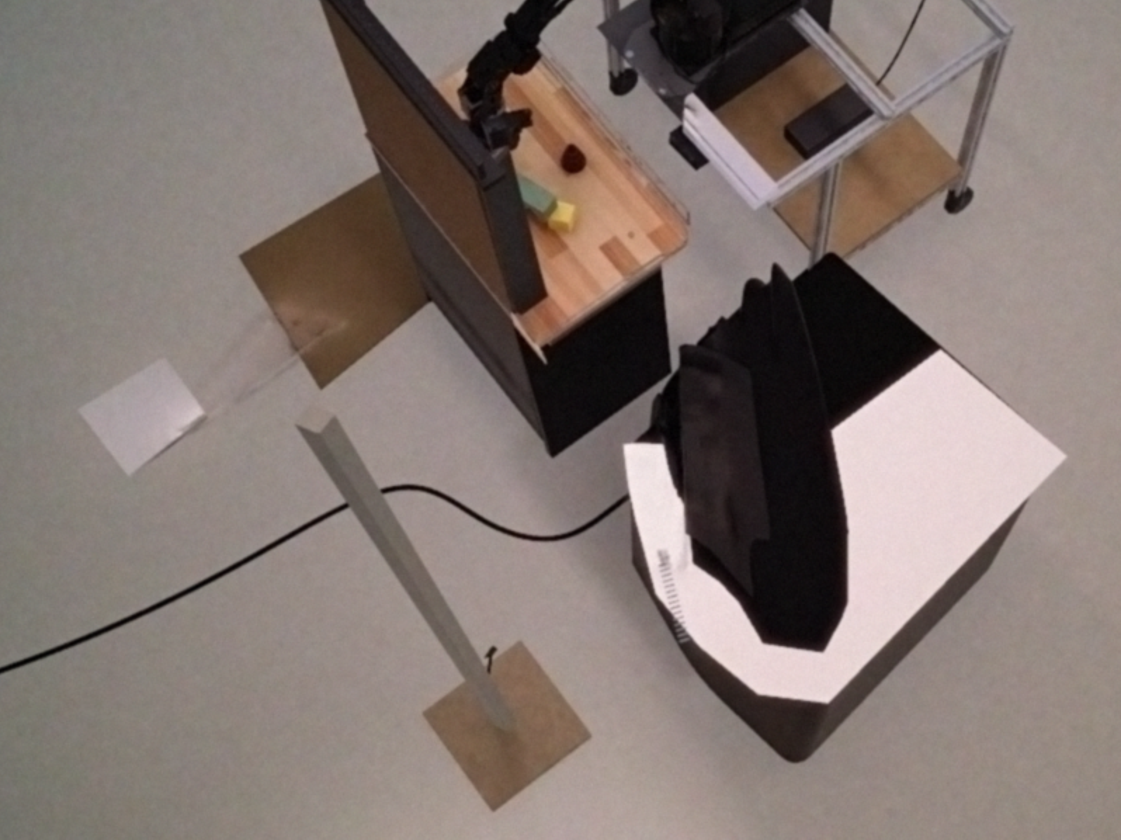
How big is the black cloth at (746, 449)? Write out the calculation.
Physical size ≈ 42.8 cm
Endpoints: (715, 324), (796, 648)
Apparent size = sqrt((796 - 715)^2 + (648 - 324)^2) = 334 px
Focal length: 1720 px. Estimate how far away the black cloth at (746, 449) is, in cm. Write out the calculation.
Depth = focal length * physical size / apparent size = 1720 * 42.8 / 334 = 220.4 cm
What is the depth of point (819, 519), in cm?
212.5
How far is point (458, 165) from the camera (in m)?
1.91
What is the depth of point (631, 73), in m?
2.90
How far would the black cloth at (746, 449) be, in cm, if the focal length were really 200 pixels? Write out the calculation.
Depth = focal length * physical size / apparent size = 200 * 42.8 / 334 = 25.6 cm
